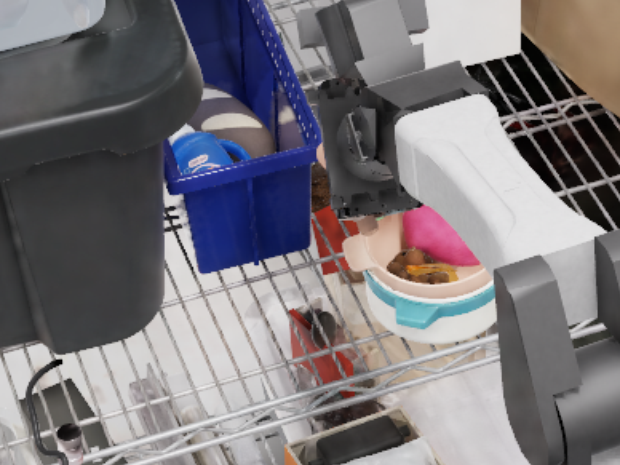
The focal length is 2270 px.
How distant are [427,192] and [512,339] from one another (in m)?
0.17

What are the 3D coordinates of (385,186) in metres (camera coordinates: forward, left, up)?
(1.630, -0.055, 0.033)

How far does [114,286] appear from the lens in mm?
1859

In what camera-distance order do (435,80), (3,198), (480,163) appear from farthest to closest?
(3,198) > (435,80) > (480,163)

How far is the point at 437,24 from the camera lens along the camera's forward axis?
210.9 cm

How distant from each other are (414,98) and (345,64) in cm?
9.7

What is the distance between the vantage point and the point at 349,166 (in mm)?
1617

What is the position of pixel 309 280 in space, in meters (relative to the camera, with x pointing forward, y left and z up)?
(3.001, 0.001, -0.063)

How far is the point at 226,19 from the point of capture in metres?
2.15

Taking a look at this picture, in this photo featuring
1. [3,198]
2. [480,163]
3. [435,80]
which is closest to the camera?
[480,163]

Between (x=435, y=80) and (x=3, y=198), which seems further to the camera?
(x=3, y=198)

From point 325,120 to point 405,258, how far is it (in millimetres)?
295

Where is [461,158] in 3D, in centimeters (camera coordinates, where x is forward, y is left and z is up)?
(138.6, -9.2, 4.5)

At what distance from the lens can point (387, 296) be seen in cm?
186.5

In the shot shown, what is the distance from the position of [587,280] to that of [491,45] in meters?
0.86

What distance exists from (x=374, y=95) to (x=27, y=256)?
44.7 cm

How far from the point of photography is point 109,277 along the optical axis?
1.85 m

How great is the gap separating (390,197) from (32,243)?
32.1cm

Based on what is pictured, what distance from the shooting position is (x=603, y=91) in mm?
2094

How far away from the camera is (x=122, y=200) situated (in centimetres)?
178.9

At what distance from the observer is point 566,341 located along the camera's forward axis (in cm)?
127.8
